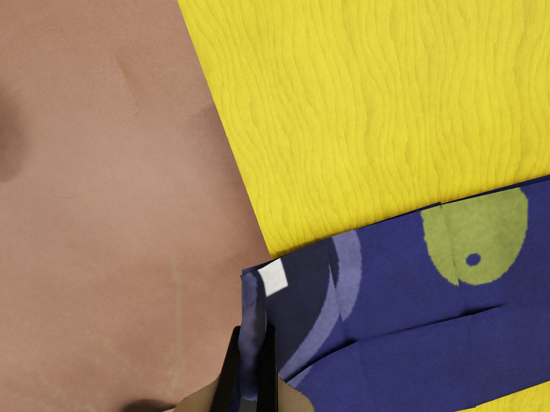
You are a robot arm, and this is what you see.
How far is the surface at column 440, row 314 from me, looking through this camera?
10.2cm.
If you stretched a string from the surface at column 440, row 314 straight to the surface at column 339, row 388, how long would it be?
8.0cm.
Camera-to-surface at column 422, row 121 range?
9.0cm.
Estimate the true distance between the surface at column 146, row 190 and the surface at column 506, row 299.
31.4cm.
Which is farther out, the surface at column 339, row 388 or the surface at column 74, row 37?
The surface at column 74, row 37.
